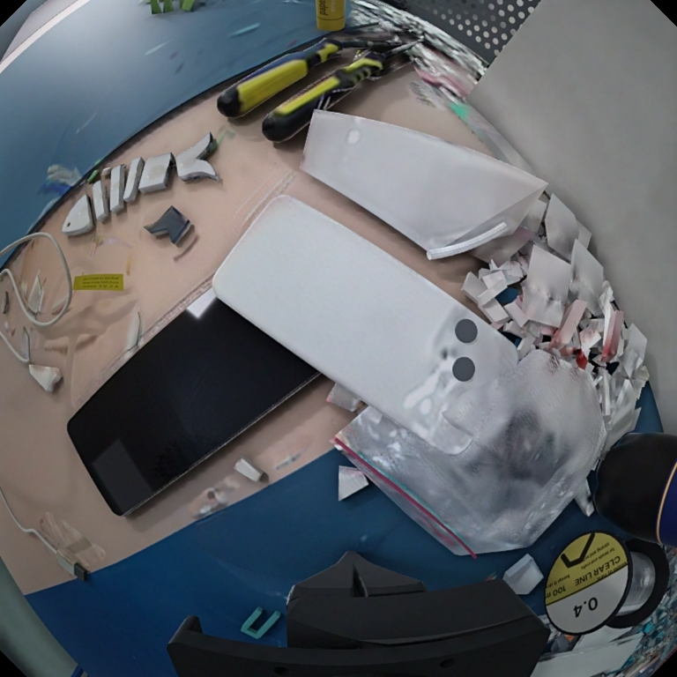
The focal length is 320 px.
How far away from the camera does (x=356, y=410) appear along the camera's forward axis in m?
0.150

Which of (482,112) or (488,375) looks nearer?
(488,375)

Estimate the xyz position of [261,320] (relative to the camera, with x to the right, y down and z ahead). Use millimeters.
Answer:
(-35, -8, 140)

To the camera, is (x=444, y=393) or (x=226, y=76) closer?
(x=444, y=393)

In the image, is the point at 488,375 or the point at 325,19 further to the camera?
the point at 325,19

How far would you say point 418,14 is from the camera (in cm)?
19.0

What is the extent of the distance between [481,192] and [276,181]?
116 mm

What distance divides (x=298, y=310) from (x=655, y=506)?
0.212m

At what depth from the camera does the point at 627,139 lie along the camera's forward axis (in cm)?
9.7

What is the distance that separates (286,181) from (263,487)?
17.3 centimetres

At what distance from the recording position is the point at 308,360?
13.8cm

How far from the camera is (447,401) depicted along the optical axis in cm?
13.4

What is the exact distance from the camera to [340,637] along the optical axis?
2.31 inches

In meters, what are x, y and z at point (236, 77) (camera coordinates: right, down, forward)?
(-0.081, -0.208, 0.183)

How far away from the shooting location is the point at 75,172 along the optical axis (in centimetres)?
17.0

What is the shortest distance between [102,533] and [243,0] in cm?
52.8

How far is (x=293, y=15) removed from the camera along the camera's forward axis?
0.639 feet
